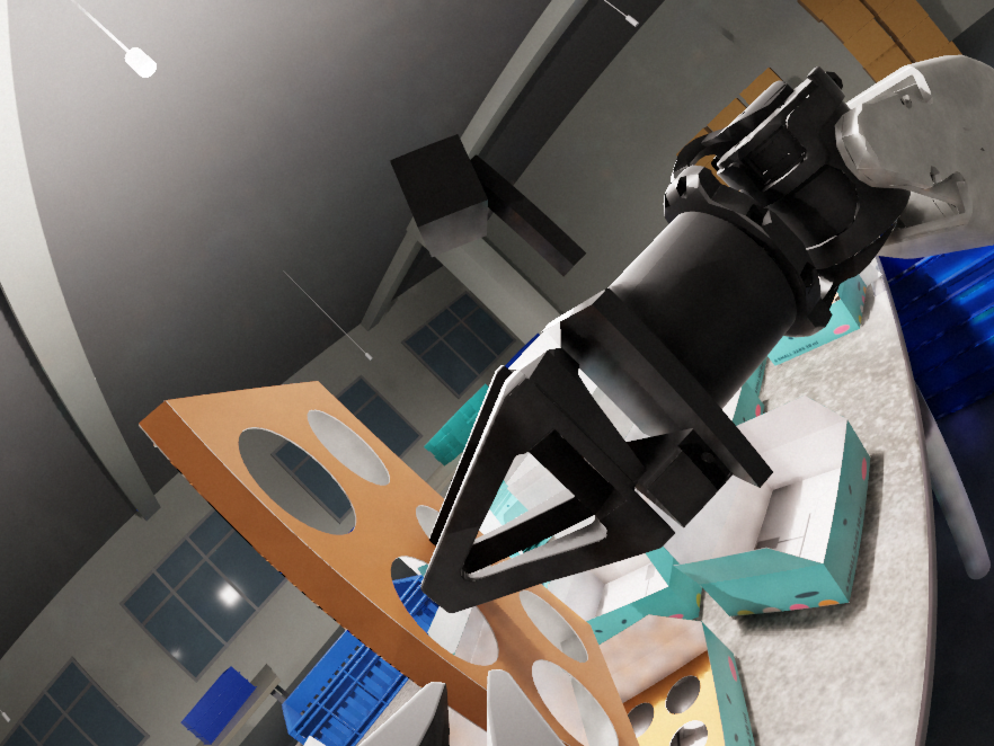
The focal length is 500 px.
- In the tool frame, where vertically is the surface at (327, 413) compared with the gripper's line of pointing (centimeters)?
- Up: 3.2 centimeters
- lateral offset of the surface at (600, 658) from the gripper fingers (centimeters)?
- Right: 5.4 centimeters
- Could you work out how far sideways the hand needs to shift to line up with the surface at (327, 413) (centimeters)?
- Left: 6.7 centimeters
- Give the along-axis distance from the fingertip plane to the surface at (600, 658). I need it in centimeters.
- 12.8 centimeters
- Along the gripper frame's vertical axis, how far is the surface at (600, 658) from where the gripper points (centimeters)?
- Down: 8.2 centimeters
